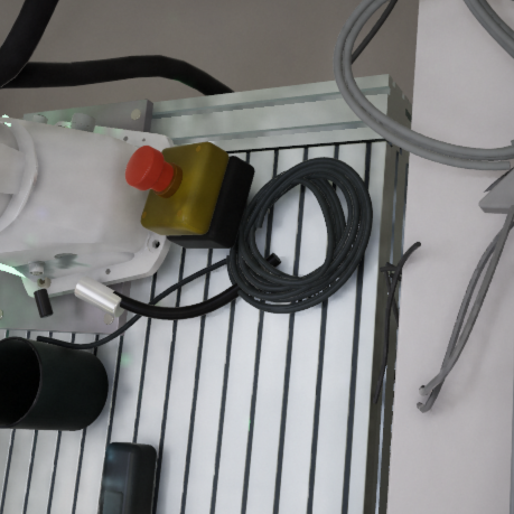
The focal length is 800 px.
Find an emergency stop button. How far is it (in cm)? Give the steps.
Pixel: (196, 197)
Endpoints: (125, 175), (245, 208)
Size in the image = √((245 - 125)² + (208 - 175)²) = 124 px
Real size ≈ 10.8 cm
Depth = focal length × real size / size in the image = 800 × 10.8 / 124 = 69.7 cm
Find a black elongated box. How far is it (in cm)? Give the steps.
Pixel: (137, 489)
Endpoints: (102, 476), (154, 481)
Size in the image = √((154 - 102)² + (481 - 476)²) = 52 px
Real size ≈ 4.7 cm
Depth = focal length × real size / size in the image = 800 × 4.7 / 52 = 72.3 cm
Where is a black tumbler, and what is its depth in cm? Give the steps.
Pixel: (74, 385)
Endpoints: (39, 430), (43, 342)
Size in the image = √((43 - 39)² + (430 - 342)²) = 88 px
Real size ≈ 7.9 cm
Depth = focal length × real size / size in the image = 800 × 7.9 / 88 = 71.8 cm
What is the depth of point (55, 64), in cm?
72.5
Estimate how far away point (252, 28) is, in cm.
171.1
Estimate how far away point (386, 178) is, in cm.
69.2
